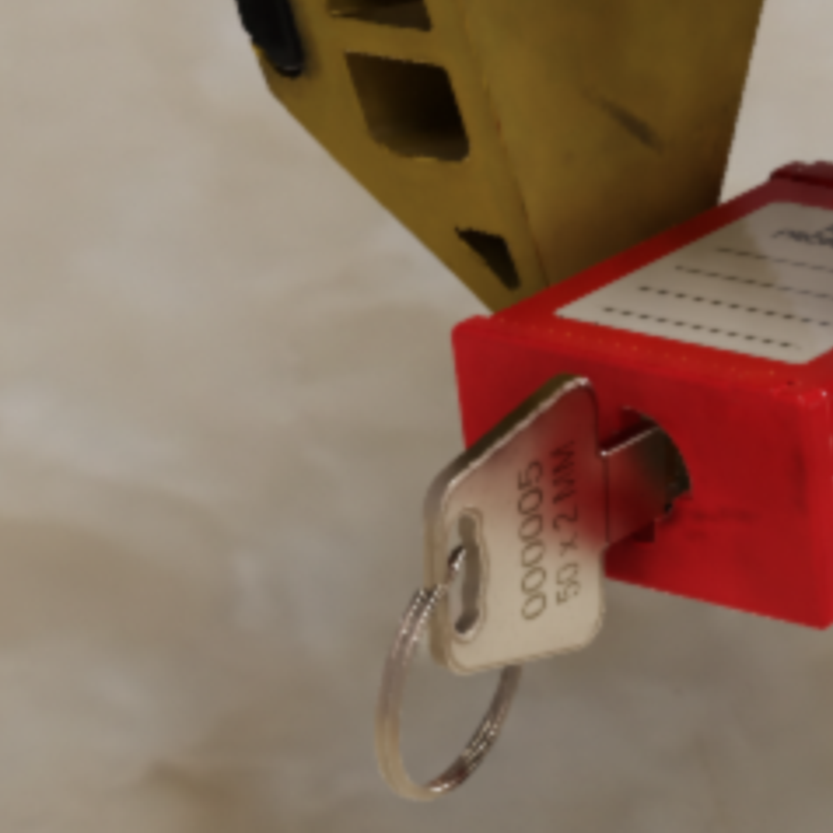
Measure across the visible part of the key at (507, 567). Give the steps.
Real size ≈ 3.4 cm
Opposite edges: (385, 776), (598, 414)
Size in pixels = √((598 − 385)² + (776 − 414)²) = 420 px
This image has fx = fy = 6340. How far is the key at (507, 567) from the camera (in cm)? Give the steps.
Depth = focal length × real size / size in pixels = 6340 × 3.4 / 420 = 51.3 cm
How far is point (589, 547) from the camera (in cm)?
51.1
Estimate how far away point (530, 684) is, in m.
0.650
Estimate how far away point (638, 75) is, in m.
0.538
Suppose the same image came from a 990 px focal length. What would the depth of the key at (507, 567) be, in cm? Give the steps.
Depth = focal length × real size / size in pixels = 990 × 3.4 / 420 = 8.0 cm
